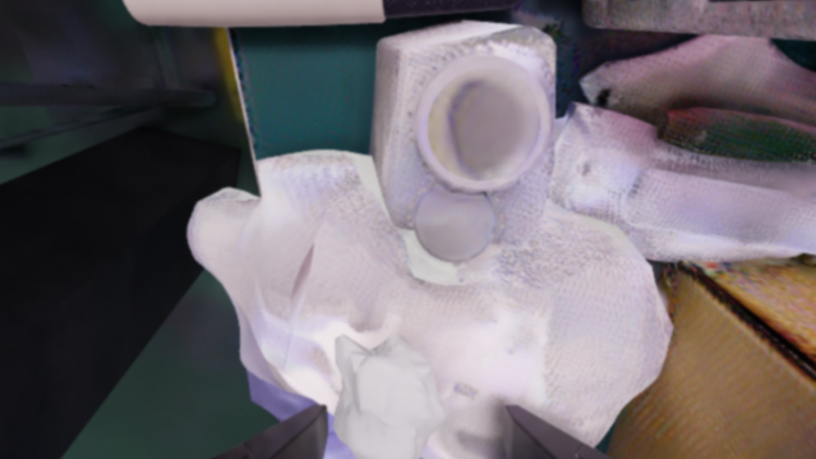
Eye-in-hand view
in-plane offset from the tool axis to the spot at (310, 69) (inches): 1.7 to the left, then 4.0 up
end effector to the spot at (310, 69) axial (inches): 3.5
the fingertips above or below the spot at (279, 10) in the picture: below
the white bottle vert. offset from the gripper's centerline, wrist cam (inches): 3.2 up
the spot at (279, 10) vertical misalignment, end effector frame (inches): 4.7 up
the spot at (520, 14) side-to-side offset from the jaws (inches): 1.6 to the right
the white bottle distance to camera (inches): 5.8
